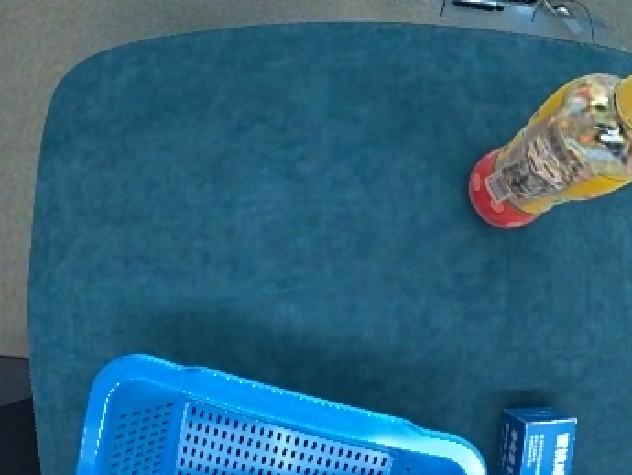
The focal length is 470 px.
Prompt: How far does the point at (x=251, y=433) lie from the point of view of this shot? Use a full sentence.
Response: In camera coordinates, the point at (x=251, y=433) has a depth of 365 millimetres.

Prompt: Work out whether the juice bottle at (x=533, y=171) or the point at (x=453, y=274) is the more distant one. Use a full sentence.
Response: Of the juice bottle at (x=533, y=171) and the point at (x=453, y=274), the more remote from the camera is the point at (x=453, y=274).

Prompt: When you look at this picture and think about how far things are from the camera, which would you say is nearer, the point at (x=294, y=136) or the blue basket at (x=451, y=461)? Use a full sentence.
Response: When the point at (x=294, y=136) and the blue basket at (x=451, y=461) are compared by distance to the camera, the closer is the blue basket at (x=451, y=461).

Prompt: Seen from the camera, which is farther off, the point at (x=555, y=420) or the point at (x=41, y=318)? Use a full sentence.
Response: Of the point at (x=555, y=420) and the point at (x=41, y=318), the more remote from the camera is the point at (x=41, y=318).

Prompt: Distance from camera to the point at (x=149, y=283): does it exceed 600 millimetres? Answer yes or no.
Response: no

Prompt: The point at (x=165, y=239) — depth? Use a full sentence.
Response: By my estimate, the point at (x=165, y=239) is 393 millimetres from the camera.

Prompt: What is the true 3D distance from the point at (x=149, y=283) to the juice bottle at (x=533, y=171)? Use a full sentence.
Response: The vector from the point at (x=149, y=283) to the juice bottle at (x=533, y=171) has a length of 314 millimetres.

